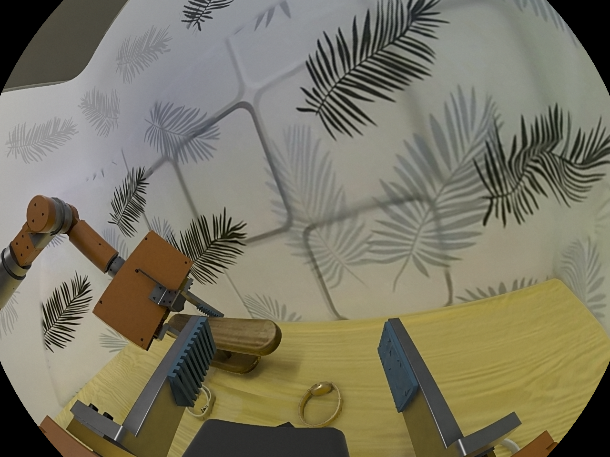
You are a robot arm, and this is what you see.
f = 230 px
fingertip line-up move for the gold watch at 323,386 (inches): 1.1 to the right and 6.6 down
wrist-cam vertical offset from the gripper axis to pixel 295,403 (inches): 7.9 down
TCP delta to pixel 452,362 (inches): 7.4 to the right, 5.3 down and 2.6 forward
pixel 300,332 distance from fingertips (inches): 11.8
approach-axis distance from fingertips to the gold watch at 323,386 (inches): 3.3
sideways move to pixel 295,403 (inches): 0.3 to the left
